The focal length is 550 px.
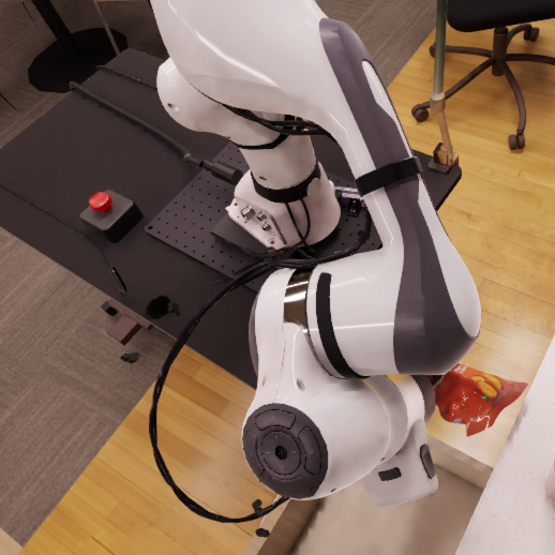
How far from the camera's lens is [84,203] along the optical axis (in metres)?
1.31

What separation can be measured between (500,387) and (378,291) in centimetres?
36.3

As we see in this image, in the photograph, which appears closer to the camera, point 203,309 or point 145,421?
point 203,309

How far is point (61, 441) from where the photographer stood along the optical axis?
6.153ft

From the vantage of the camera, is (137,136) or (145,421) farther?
(145,421)

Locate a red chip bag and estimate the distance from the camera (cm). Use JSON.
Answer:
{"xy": [486, 394], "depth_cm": 62.3}

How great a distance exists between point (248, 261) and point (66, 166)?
0.58 m

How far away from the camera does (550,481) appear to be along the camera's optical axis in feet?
1.94

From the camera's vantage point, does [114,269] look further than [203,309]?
Yes

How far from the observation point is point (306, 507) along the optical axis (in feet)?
2.72

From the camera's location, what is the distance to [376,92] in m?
0.37

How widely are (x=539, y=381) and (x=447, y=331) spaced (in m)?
0.44

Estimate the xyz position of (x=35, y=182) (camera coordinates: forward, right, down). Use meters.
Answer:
(1.388, -0.538, -0.216)

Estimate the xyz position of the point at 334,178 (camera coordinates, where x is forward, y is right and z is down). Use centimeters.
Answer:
(113.6, 12.4, -20.4)

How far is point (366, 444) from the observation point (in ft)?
1.29

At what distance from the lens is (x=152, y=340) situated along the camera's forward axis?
2.00 m

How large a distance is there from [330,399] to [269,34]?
247mm

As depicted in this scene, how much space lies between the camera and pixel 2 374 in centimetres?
209.3
